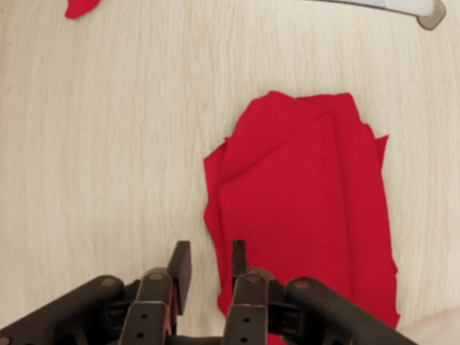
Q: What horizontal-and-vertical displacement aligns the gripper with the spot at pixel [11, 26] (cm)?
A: left: 18.0cm, then up: 16.1cm
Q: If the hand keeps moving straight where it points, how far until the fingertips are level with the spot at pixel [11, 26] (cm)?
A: 8.1cm
